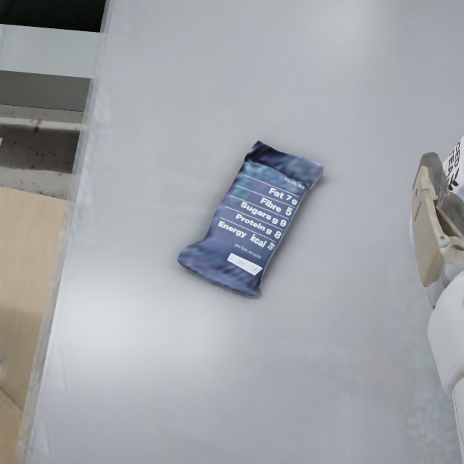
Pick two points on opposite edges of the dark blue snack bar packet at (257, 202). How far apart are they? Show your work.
Real size ≈ 12.2 cm
Opposite edges: (214, 282), (284, 153)
Size in the image = √((284 - 214)² + (282 - 153)²) = 147 px
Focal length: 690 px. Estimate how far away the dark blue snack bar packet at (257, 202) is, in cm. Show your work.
Distance = focal length · real size / size in the image = 690 · 12.2 / 147 = 57.3 cm
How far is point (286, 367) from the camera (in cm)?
52.8
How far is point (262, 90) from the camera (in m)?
0.612
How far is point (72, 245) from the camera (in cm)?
56.3
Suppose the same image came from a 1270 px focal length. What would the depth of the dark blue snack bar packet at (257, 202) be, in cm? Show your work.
Distance = focal length · real size / size in the image = 1270 · 12.2 / 147 = 105.4 cm
